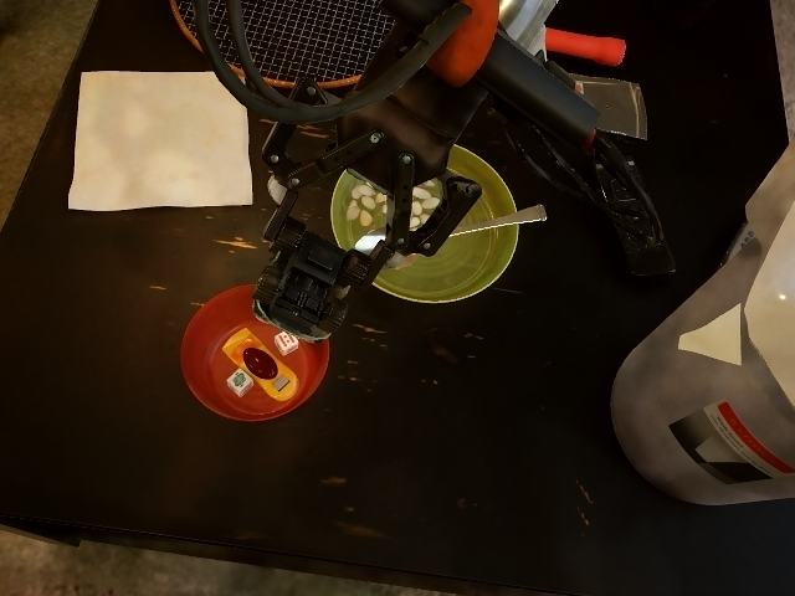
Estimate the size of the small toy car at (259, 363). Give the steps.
Physical span ≈ 7.4 cm
Opposite edges: (231, 336), (293, 394)
Apparent span = √((293 − 231)² + (394 − 336)²) = 85 px
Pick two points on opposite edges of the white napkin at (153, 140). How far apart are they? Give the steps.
Physical span ≈ 16.4 cm
Opposite edges: (76, 140), (248, 140)
Apparent span = 248 − 76 = 172 px
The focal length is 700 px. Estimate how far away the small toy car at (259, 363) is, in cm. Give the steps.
Distance from the camera = focal length × physical span ÷ apparent span = 700 × 7.4 ÷ 85 = 60.9 cm
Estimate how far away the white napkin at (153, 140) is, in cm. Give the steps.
Distance from the camera = focal length × physical span ÷ apparent span = 700 × 16.4 ÷ 172 = 66.7 cm
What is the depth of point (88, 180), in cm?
66.7
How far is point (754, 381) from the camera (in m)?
0.41
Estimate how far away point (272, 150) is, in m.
0.44
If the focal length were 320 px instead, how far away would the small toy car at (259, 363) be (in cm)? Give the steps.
Distance from the camera = focal length × physical span ÷ apparent span = 320 × 7.4 ÷ 85 = 27.9 cm
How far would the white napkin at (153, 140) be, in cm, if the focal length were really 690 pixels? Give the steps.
Distance from the camera = focal length × physical span ÷ apparent span = 690 × 16.4 ÷ 172 = 65.8 cm
